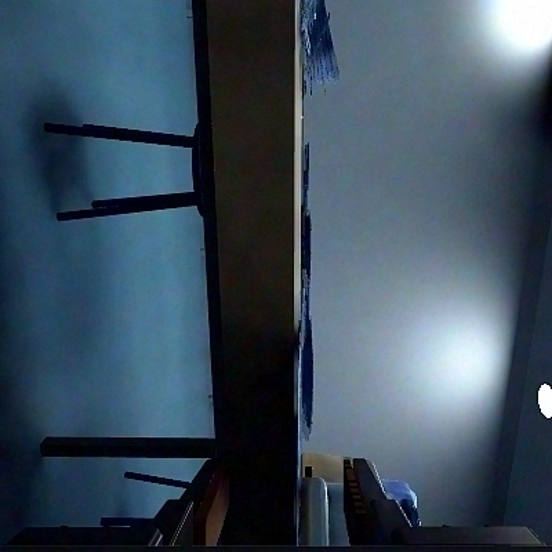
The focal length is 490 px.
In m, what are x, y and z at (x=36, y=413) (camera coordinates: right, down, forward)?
(-0.668, 0.386, 1.410)

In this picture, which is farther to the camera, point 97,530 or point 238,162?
point 238,162

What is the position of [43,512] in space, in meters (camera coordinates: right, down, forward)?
(-0.668, 0.684, 1.447)

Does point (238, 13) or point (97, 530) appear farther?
point (238, 13)

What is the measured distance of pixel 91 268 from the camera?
1.77 metres

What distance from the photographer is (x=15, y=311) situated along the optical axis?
4.299 ft

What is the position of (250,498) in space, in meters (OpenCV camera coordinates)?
(-0.010, 0.087, 0.191)

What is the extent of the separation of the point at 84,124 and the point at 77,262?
46.6cm

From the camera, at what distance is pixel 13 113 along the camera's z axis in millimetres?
1298

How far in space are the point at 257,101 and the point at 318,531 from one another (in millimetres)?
548

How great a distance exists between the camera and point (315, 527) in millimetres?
570

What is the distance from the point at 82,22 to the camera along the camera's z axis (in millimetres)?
1690

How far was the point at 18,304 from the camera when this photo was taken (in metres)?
1.32

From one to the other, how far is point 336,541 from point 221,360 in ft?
1.09

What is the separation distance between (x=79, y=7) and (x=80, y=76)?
8.77 inches

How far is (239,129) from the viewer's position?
150 mm

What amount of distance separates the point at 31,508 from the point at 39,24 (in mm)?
1347

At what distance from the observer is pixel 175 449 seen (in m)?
1.41

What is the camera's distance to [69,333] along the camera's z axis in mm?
1605

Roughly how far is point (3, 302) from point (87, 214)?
38.1 cm
